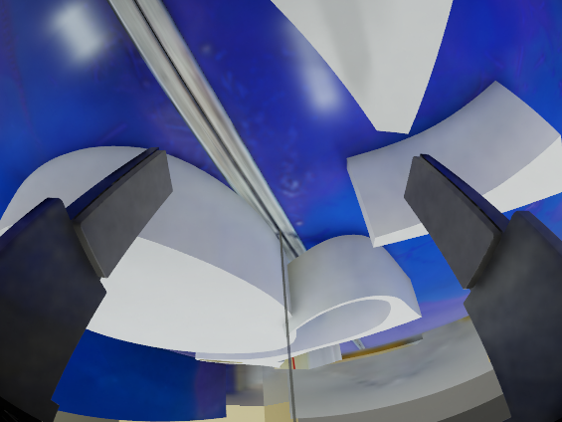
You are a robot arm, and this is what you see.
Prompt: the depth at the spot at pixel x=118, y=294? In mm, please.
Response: 296

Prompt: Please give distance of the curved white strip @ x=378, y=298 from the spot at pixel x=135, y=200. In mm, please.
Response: 350

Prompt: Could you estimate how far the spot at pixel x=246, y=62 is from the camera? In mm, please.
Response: 191

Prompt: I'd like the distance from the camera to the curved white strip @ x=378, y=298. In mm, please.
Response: 335

